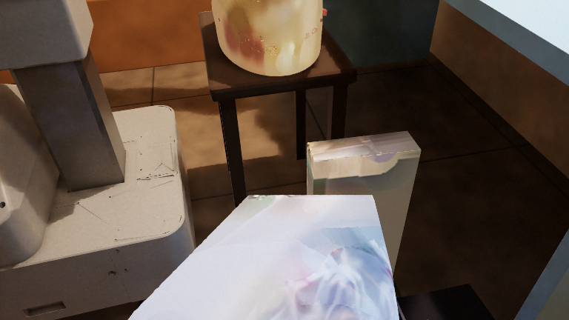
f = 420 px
> Which one is farther, camera-wise: point (98, 292) or point (449, 167)?
point (449, 167)
> I'd like the distance from the camera to point (251, 53). Answer in feet. Leave out the unit.
2.6
> Which sits closer to the camera, point (473, 51) or point (561, 138), in this frame?
point (561, 138)
> For this image, determine the depth of point (461, 175). Answer in feet. Leave out the unit.
4.3
> Camera-to-point (551, 80) range? Answer in feet. Leave out the unit.
4.2
